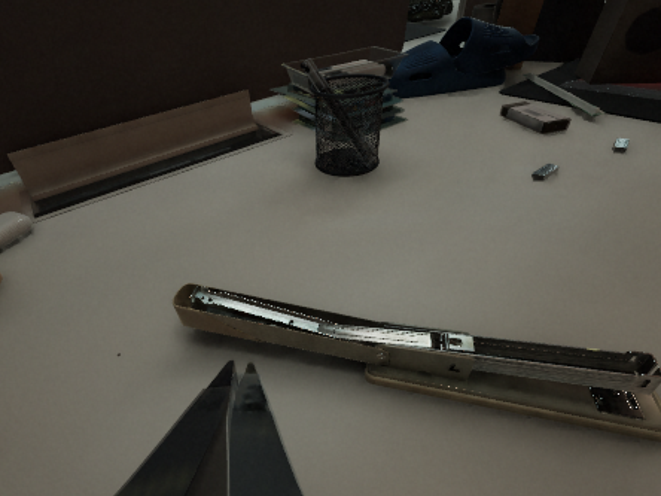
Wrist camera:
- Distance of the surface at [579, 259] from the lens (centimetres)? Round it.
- 34 cm, roughly.
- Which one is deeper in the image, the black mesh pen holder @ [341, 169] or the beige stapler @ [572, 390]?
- Looks like the black mesh pen holder.
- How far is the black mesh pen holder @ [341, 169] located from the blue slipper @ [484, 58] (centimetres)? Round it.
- I get 43 cm.
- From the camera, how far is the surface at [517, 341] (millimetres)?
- The surface at [517, 341] sits about 225 mm away.
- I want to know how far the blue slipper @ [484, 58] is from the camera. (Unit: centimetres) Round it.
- 70 cm or so.
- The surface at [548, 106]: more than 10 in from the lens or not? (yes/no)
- Yes.
